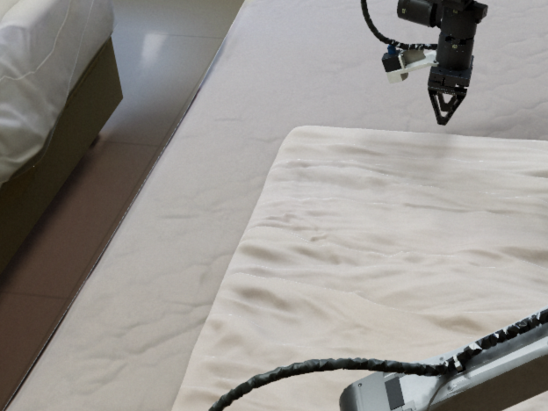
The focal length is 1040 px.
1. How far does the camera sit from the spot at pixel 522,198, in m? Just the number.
1.56
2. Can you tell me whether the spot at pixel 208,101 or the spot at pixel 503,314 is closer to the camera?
spot at pixel 503,314
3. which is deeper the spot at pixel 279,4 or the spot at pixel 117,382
spot at pixel 279,4
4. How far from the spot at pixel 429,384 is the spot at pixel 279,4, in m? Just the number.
1.42
